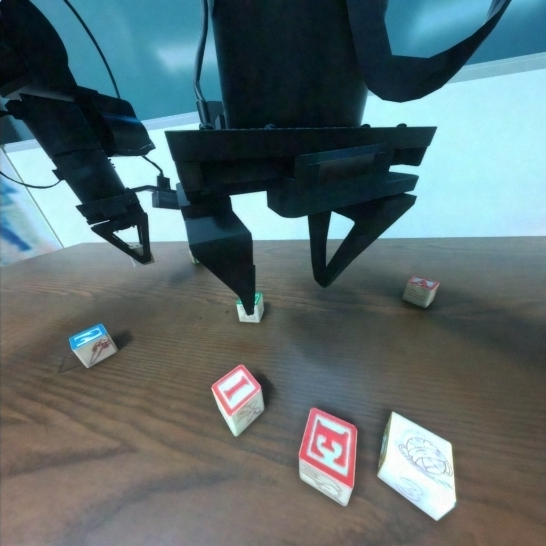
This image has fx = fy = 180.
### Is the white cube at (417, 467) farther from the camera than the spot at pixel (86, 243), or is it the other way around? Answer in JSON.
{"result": "spot at pixel (86, 243)"}

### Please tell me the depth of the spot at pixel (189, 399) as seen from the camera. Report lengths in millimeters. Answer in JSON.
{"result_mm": 168}

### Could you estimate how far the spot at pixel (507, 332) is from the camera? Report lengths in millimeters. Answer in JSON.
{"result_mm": 208}

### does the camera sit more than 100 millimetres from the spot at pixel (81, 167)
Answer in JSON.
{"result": true}

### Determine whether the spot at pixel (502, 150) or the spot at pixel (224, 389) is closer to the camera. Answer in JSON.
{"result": "spot at pixel (224, 389)"}

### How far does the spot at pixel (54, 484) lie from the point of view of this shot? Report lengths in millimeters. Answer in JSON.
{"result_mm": 125}

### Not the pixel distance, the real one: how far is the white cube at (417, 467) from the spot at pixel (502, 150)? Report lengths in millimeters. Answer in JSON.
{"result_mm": 729}

